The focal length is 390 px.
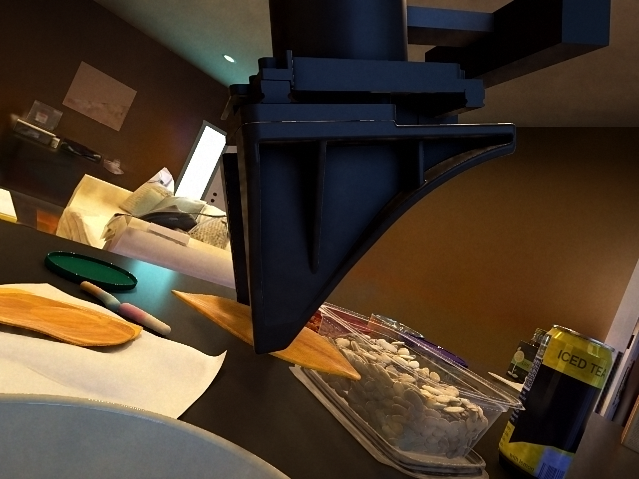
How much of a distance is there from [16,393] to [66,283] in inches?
12.42

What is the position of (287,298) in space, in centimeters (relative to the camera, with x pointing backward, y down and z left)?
(-14.2, 2.2, 1.2)

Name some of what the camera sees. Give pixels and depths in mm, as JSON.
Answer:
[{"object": "gummy worm", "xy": [157, 325], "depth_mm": 325}, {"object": "green round lid", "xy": [94, 267], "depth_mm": 425}, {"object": "drink can", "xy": [564, 374], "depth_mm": 349}]

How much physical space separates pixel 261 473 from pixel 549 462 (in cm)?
35.5

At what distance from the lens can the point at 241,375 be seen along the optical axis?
31.7 cm

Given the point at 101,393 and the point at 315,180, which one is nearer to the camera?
the point at 315,180

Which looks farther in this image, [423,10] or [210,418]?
[210,418]

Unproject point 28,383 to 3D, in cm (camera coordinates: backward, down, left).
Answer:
(-19.3, 7.1, 14.3)

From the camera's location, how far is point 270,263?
0.453 feet

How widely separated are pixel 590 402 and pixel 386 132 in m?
0.356

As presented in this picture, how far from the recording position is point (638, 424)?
2.664 feet

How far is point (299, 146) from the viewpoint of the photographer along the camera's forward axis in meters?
0.134

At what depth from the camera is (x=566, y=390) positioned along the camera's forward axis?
1.132 ft

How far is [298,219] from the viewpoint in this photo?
0.139 meters

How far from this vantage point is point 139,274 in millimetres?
494

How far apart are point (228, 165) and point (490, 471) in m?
0.350

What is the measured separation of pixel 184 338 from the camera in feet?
1.133

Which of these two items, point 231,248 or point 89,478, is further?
point 231,248
